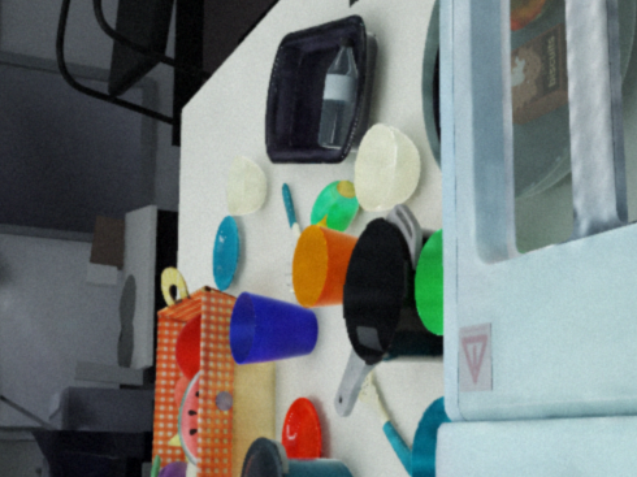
How far is the blue cup near <263, 337> from me, looking through this camera? 106.1 cm
How far is point <419, 144> from me, looking through this camera? 94.5 cm
How far is point <350, 325> from me, looking through this camera? 85.9 cm
How far is the cream bowl near <384, 148> from me, looking through this camera? 97.4 cm
How far is point <345, 358> from me, looking through this camera? 104.0 cm
How far is the pot near <368, 293> from me, looking through this camera? 87.6 cm
